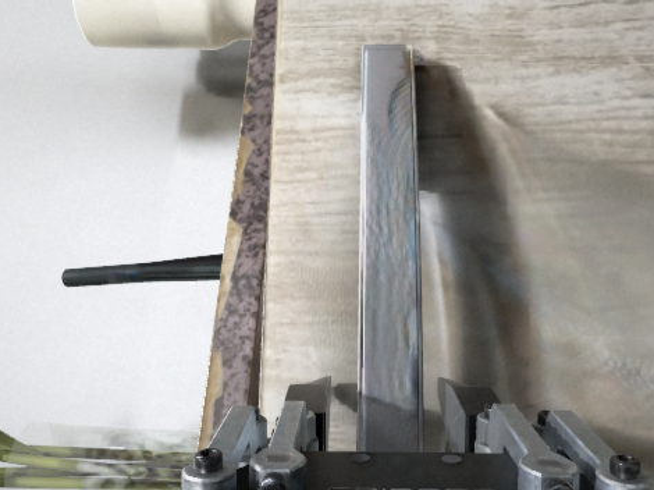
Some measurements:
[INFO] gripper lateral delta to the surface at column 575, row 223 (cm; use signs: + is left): -7.8
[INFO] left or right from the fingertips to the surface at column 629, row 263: right
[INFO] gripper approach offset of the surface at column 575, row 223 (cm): 2.6
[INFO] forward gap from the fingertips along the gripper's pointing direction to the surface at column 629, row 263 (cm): 1.9
